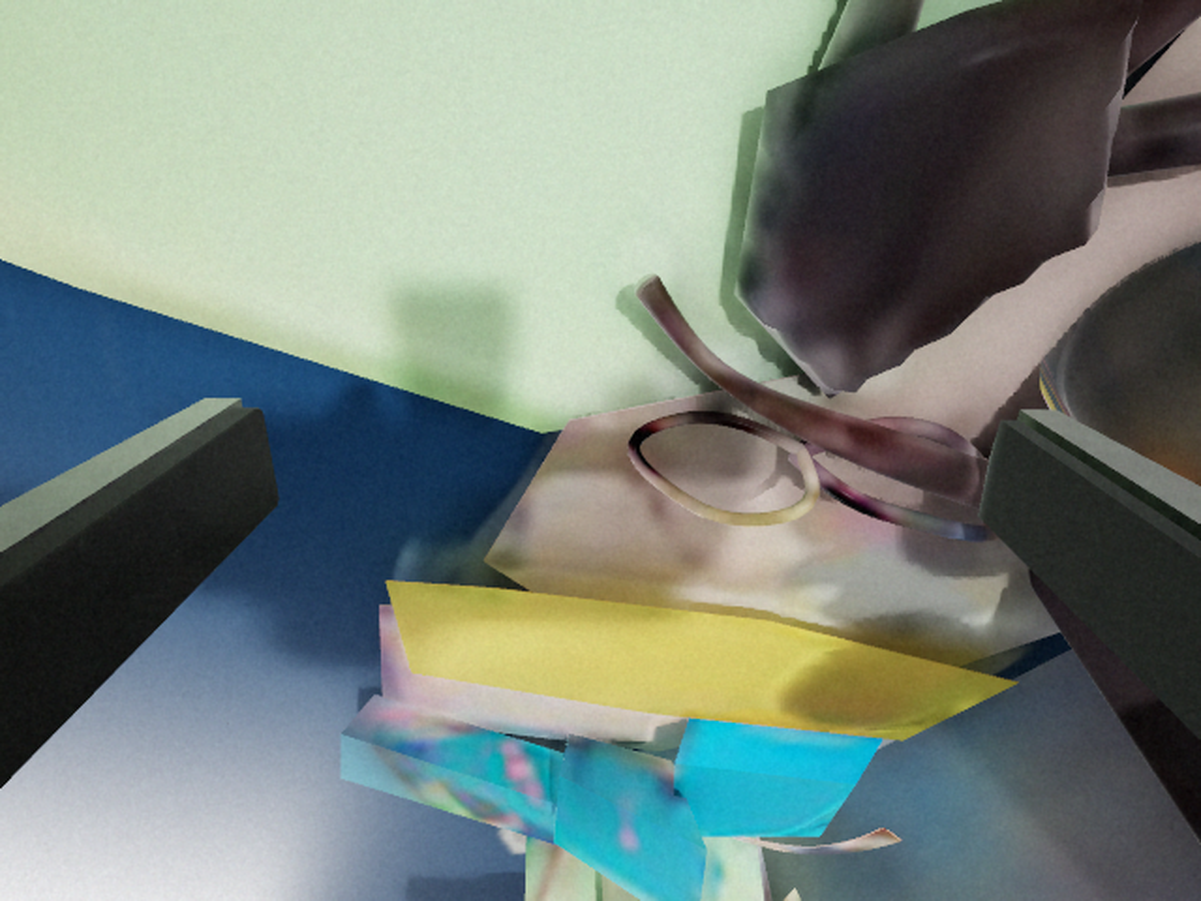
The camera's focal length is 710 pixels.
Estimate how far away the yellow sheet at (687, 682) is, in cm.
29.4
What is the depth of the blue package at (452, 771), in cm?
32.3
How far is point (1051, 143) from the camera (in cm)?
11.7
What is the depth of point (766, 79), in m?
0.13
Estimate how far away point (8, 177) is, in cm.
14.6
